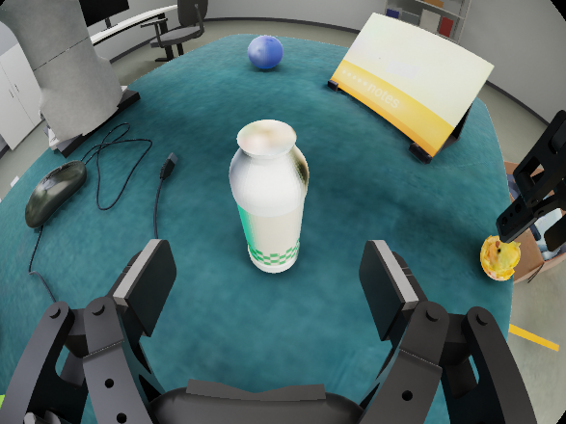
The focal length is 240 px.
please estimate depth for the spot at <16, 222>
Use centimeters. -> It's about 19.6 cm away.
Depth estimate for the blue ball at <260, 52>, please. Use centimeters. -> 34.6 cm from the camera.
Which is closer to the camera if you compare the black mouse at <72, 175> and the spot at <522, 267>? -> Pretty sure it's the black mouse at <72, 175>.
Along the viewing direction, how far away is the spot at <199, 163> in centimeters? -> Its depth is about 24.6 cm.
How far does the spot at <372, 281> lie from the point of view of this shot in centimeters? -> It's roughly 8.8 cm from the lens.
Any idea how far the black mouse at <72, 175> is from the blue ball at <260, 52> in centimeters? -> roughly 34.4 cm
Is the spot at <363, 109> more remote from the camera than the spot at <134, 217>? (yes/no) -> Yes.
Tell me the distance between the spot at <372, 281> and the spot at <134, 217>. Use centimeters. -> They're about 21.8 cm apart.
